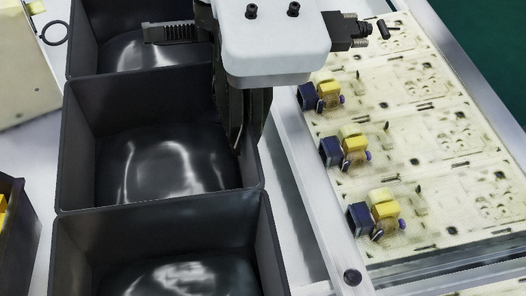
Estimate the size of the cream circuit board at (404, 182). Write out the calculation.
True size ≈ 15.0 cm
Edges: (337, 198), (514, 158)
Size in the image = √((514 − 337)² + (198 − 158)²) = 181 px
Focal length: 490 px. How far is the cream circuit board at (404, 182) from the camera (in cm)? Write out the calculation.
Depth = focal length × true size / size in the image = 490 × 15.0 / 181 = 40.6 cm
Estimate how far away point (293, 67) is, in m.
0.224
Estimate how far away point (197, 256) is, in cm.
31.1
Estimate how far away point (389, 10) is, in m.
0.610
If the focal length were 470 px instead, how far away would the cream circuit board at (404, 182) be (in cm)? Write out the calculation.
Depth = focal length × true size / size in the image = 470 × 15.0 / 181 = 39.0 cm
